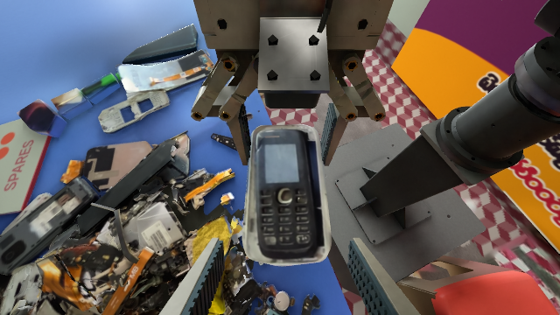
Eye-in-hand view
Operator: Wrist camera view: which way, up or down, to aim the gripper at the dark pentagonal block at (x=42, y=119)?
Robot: Up.
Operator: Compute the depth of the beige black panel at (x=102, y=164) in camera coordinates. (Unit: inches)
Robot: 12.1 inches.
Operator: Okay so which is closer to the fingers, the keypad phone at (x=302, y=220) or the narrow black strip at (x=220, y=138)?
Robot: The keypad phone.
